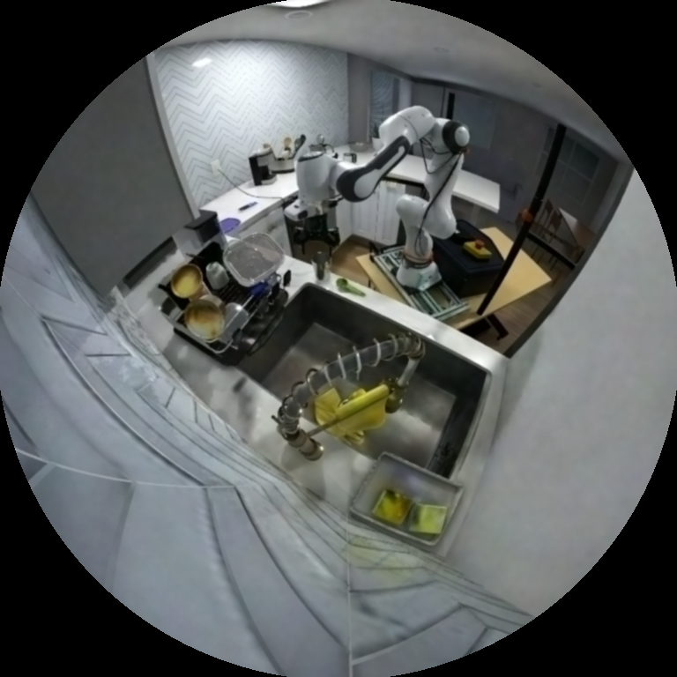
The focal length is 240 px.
(1) In this picture, how far from the camera is the faucet spout @ (414, 355)? Roughly is fine.
Solution: 28 centimetres or so.
(2) What's the distance to pixel (301, 389) from the camera position? Roughly is fine.
Solution: About 22 centimetres from the camera.
(3) I wonder if the sponge @ (435, 515) is further away from the camera than the metal cup @ (320, 268).
Solution: no
